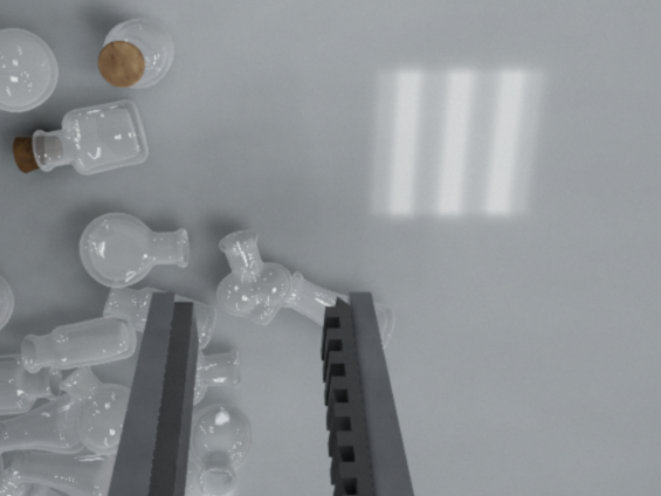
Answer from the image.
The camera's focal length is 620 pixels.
fingertip-to-small corked square bottle near (87, 147) distance: 7 centimeters
TCP to the tube bottle near (95, 336) along tool axis: 3 centimeters
TCP lateral offset to the tube bottle near (95, 336): left: 4 centimeters
